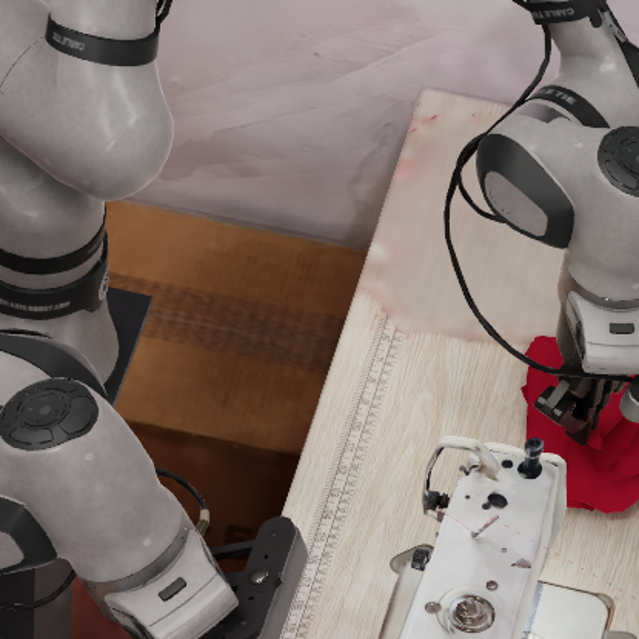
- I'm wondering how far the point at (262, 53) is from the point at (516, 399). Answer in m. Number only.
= 0.47
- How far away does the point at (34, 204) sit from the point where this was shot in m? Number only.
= 4.33
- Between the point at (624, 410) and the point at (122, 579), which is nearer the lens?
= point at (122, 579)
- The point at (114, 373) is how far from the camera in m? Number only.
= 4.55
